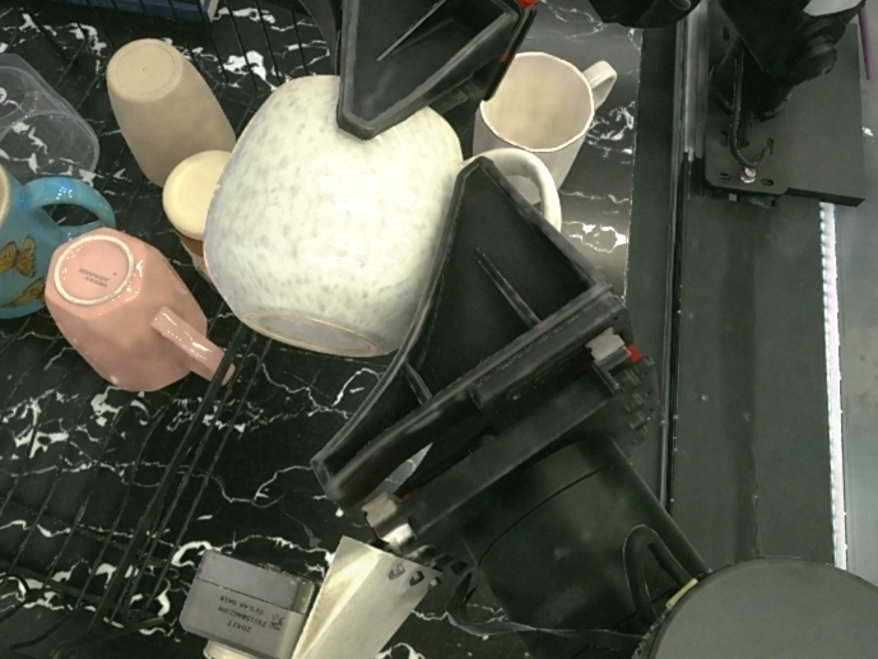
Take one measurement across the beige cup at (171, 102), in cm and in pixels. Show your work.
Real span ≈ 6.8 cm
Endpoints: (121, 129), (206, 84)
Span in the image = √((206 − 121)² + (129 − 84)²) = 96 px
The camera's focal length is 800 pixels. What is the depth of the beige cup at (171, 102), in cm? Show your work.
Depth = focal length × real span ÷ span in the image = 800 × 6.8 ÷ 96 = 56.7 cm
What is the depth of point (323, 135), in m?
0.269
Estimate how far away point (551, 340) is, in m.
0.221
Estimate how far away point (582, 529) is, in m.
0.217
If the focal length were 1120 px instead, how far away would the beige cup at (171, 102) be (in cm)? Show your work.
Depth = focal length × real span ÷ span in the image = 1120 × 6.8 ÷ 96 = 79.3 cm
